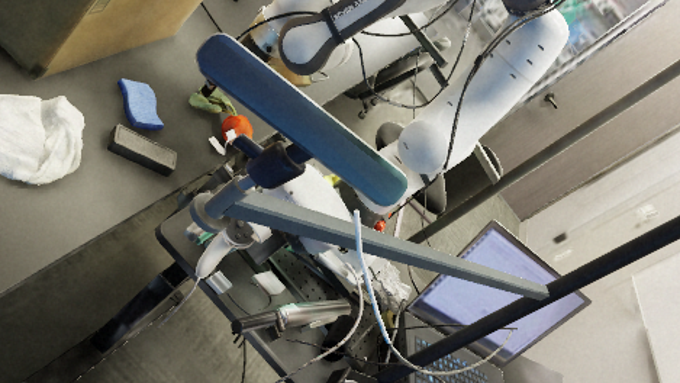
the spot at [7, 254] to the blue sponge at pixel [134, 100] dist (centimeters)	44.6
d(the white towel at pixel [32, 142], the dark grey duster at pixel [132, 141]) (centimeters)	19.3
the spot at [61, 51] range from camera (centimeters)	98.9
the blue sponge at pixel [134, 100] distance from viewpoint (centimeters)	115.0
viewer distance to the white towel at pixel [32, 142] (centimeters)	89.2
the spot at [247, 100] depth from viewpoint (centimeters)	36.7
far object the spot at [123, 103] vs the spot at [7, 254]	spot at [123, 103]
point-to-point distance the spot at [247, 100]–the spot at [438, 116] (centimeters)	61.7
